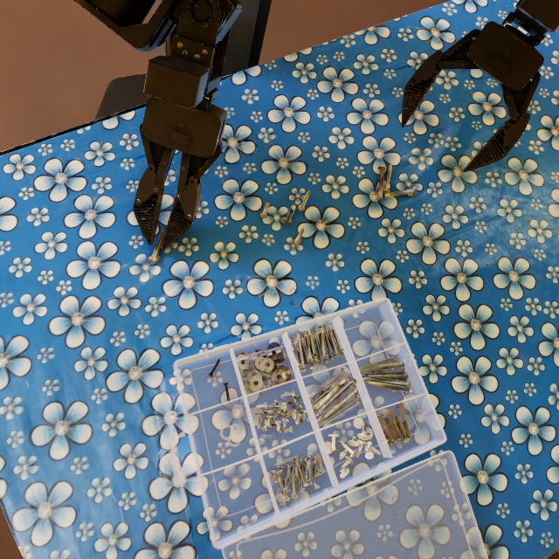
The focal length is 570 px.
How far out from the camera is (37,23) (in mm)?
1592

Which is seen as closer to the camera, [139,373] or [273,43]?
[139,373]

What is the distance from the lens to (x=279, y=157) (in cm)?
76.0

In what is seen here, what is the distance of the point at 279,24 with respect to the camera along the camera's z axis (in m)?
1.74

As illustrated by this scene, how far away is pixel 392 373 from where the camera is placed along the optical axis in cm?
68.5

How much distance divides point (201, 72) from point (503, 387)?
0.52 m

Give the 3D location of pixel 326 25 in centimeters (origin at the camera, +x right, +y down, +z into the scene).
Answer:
(14.5, -78.5, 176.7)

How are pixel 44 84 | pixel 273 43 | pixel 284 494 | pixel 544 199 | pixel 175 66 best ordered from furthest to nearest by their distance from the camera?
1. pixel 273 43
2. pixel 44 84
3. pixel 544 199
4. pixel 284 494
5. pixel 175 66

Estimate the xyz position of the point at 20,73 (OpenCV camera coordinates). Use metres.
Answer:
(-0.696, -0.552, 1.534)

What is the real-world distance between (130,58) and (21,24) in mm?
309

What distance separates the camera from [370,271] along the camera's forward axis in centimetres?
73.1

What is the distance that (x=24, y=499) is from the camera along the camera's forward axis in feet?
1.91

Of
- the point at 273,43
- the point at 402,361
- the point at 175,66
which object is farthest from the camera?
the point at 273,43

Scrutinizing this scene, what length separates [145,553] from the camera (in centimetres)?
58.6

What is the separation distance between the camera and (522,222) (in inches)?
31.31

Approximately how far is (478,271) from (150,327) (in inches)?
16.92

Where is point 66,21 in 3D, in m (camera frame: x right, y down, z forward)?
(-0.600, -0.728, 1.610)

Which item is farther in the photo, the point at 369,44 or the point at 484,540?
the point at 369,44

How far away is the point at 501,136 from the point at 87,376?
1.847 ft

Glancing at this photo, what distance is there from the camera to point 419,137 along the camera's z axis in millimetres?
810

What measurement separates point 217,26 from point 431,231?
1.280 feet

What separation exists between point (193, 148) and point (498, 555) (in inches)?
22.32

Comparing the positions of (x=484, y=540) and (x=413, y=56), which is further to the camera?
(x=413, y=56)
